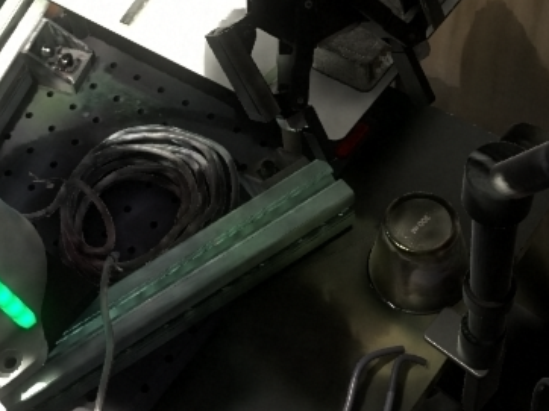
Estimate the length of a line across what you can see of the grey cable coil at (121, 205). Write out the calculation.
Physical size ≈ 13.6 cm
Opposite edges: (59, 235), (230, 155)
Size in the image = √((230 − 59)² + (235 − 155)²) = 189 px
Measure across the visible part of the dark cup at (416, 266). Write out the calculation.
Physical size ≈ 8.4 cm
Opposite edges: (407, 313), (432, 194)
Size in the image = √((432 − 407)² + (313 − 194)²) = 122 px
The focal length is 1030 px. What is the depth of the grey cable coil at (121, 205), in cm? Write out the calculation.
Distance = focal length × physical size / size in the image = 1030 × 13.6 / 189 = 74.1 cm
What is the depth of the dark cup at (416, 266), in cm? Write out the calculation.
Distance = focal length × physical size / size in the image = 1030 × 8.4 / 122 = 70.9 cm
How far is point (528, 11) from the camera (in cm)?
102.7
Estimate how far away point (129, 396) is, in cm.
67.2
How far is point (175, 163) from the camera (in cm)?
74.7
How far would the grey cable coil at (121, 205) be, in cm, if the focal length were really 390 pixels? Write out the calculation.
Distance = focal length × physical size / size in the image = 390 × 13.6 / 189 = 28.1 cm
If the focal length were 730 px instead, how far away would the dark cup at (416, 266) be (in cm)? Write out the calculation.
Distance = focal length × physical size / size in the image = 730 × 8.4 / 122 = 50.3 cm
